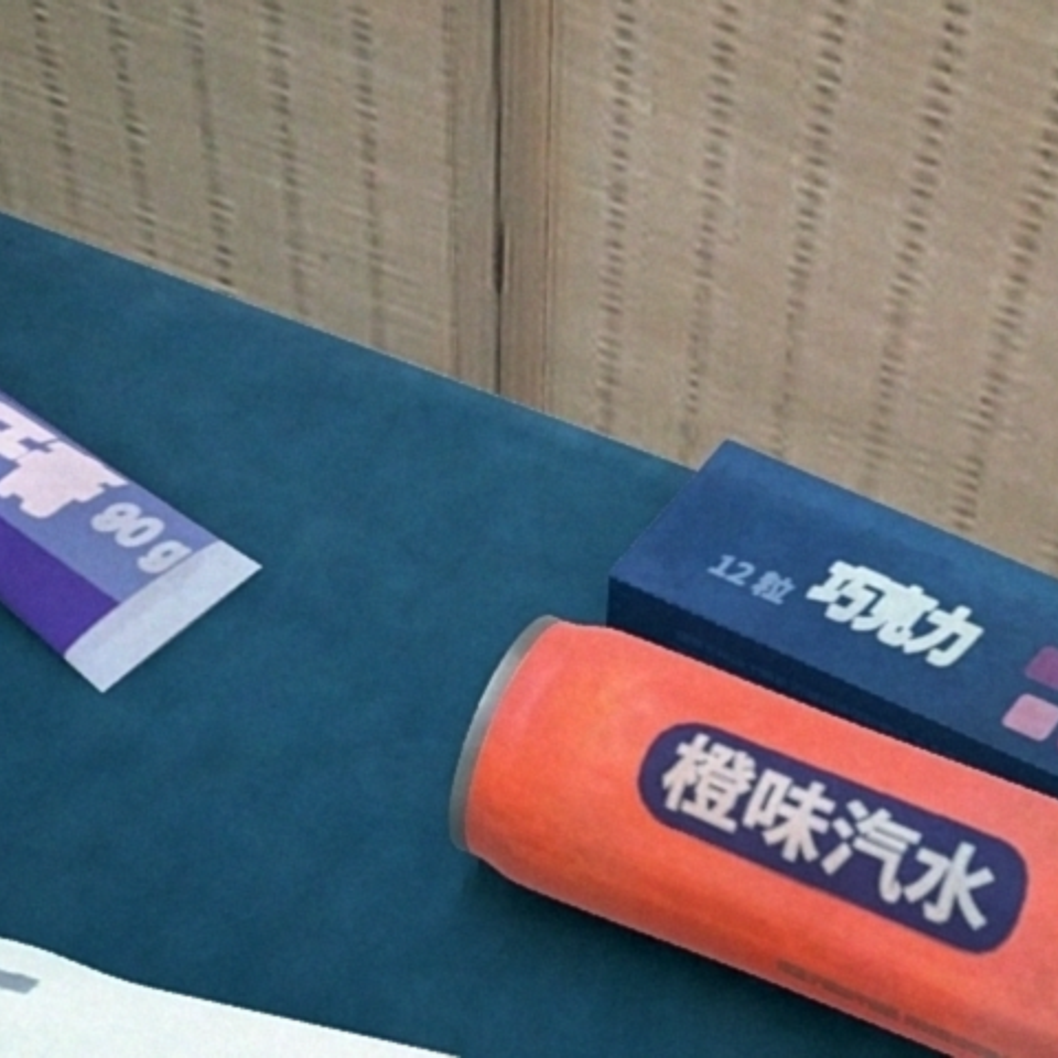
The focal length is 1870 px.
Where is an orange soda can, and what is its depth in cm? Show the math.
Pixel: (821, 858)
Edges: (793, 991), (890, 738)
Span in the image = √((890 − 793)² + (991 − 738)²) = 271 px
True span ≈ 5.4 cm
Depth = focal length × true span ÷ span in the image = 1870 × 5.4 ÷ 271 = 37.3 cm
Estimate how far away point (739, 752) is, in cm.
36.8
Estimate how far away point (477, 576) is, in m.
0.471
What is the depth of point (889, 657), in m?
0.411
